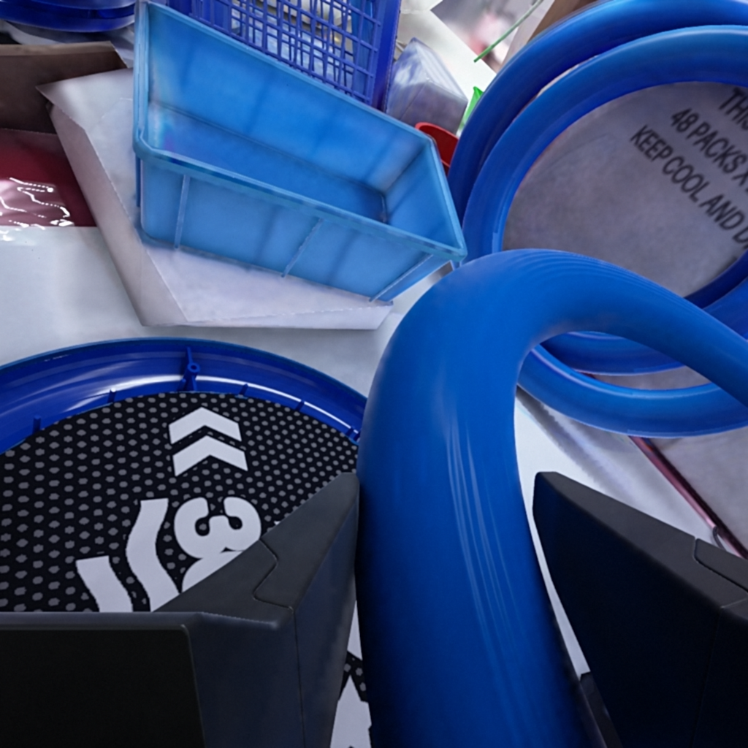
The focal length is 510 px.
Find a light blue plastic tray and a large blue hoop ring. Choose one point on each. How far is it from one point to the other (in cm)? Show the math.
Light blue plastic tray: at (216, 133), depth ≈ 34.5 cm
Large blue hoop ring: at (697, 51), depth ≈ 36.5 cm
Offset in the image plane ≈ 34.3 cm
Depth offset = 36.5 - 34.5 = 2.0 cm
Distance = √(offset in the image plane² + depth offset²) = √(34.3² + 2.0²) = 34.4 cm
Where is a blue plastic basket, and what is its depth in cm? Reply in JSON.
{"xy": [369, 63], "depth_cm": 38.6}
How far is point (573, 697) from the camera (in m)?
0.074
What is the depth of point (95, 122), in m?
0.315
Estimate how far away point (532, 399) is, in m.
0.435
